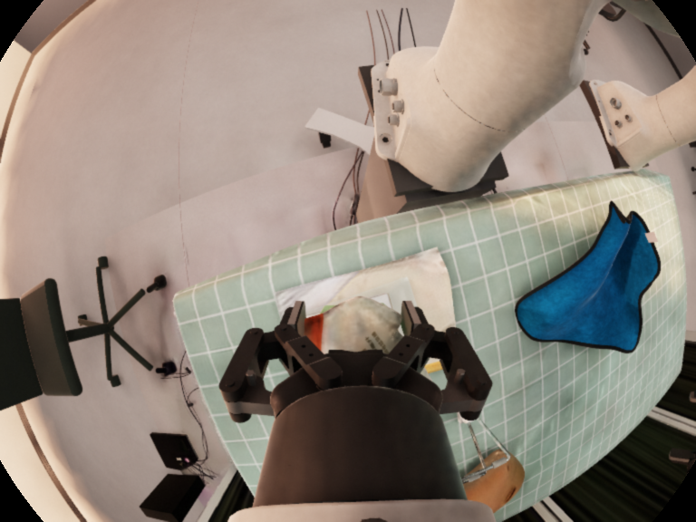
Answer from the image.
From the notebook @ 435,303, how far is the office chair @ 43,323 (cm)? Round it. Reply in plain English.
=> Somewhere around 126 cm.
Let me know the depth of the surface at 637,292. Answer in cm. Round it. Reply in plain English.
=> 30 cm from the camera.
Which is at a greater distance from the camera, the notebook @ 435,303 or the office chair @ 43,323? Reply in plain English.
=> The office chair is further.
